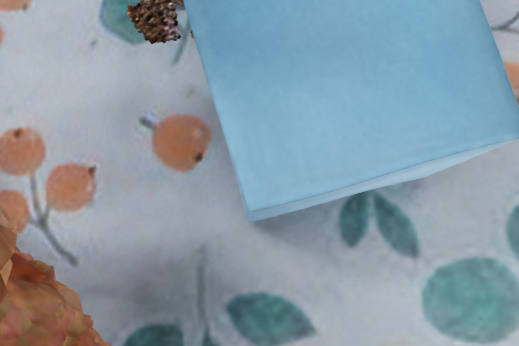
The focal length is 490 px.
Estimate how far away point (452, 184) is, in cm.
19.3
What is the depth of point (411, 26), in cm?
13.3
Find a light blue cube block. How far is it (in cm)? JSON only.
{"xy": [306, 109], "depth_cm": 13.4}
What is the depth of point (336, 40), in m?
0.135
